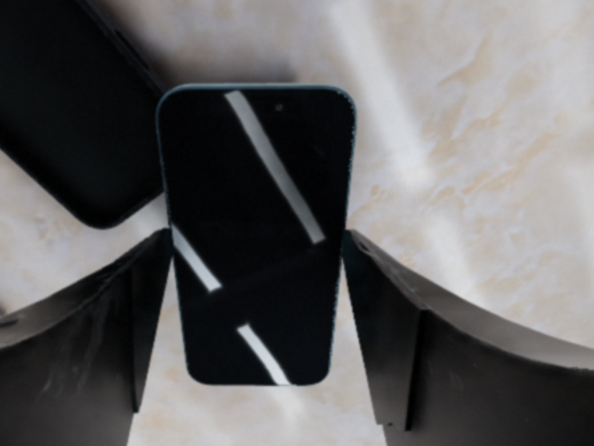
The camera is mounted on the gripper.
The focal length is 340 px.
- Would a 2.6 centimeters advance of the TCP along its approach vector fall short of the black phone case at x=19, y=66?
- yes
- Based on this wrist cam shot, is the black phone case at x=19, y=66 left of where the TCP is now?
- yes
